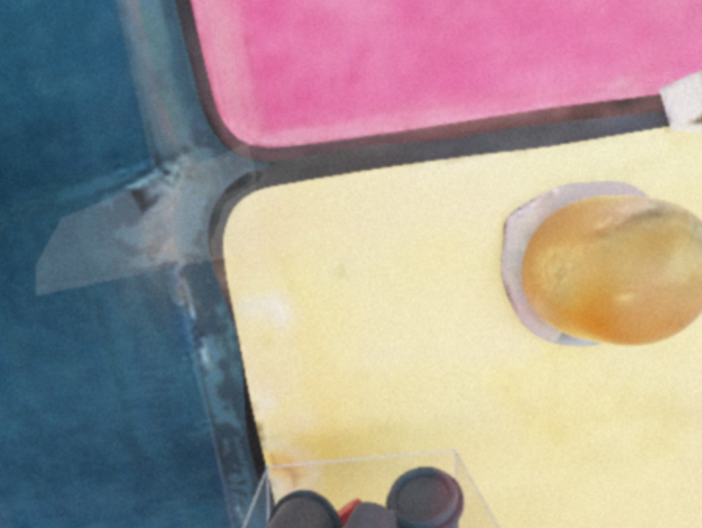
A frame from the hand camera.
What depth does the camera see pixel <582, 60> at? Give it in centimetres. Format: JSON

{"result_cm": 19.9}

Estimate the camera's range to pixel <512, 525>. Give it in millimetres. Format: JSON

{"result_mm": 218}

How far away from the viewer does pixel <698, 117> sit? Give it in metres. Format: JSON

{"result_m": 0.200}

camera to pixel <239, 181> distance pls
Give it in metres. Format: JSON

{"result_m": 0.198}

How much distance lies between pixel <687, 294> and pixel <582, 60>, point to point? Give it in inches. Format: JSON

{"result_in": 4.9}

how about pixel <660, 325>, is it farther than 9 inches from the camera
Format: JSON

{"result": false}

